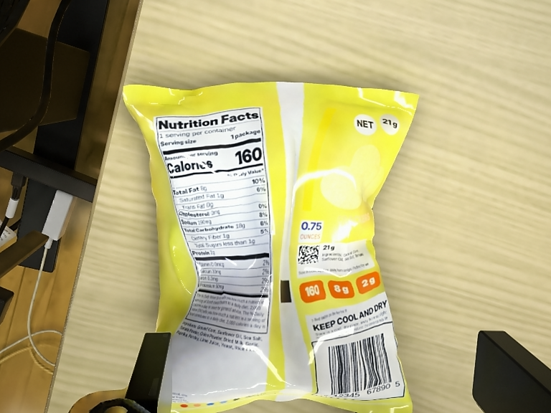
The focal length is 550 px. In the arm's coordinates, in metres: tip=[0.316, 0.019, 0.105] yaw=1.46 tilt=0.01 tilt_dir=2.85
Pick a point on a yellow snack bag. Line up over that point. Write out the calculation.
Yellow snack bag: at (282, 314)
Going straight down, the gripper lands at: (285, 272)
Offset right in the image ≈ -0.002 m
Offset up in the image ≈ -0.015 m
Image right, in the arm's axes = (cos(yaw), sin(yaw)) = (cos(1.46), sin(1.46)) = (0.111, 0.994)
Image up, in the arm's axes = (-sin(yaw), cos(yaw)) = (-0.994, 0.111)
Move = offset right * image right + offset up * image up = -0.002 * (0.111, 0.994) + (-0.015) * (-0.994, 0.111) = (0.015, -0.004) m
Goal = tip + move = (0.316, 0.019) + (0.015, -0.004) = (0.331, 0.015) m
Length of the move = sqrt(0.015^2 + (-0.004)^2) = 0.016 m
Lined up to begin with (within 0.02 m)? 0.016 < 0.02, so yes
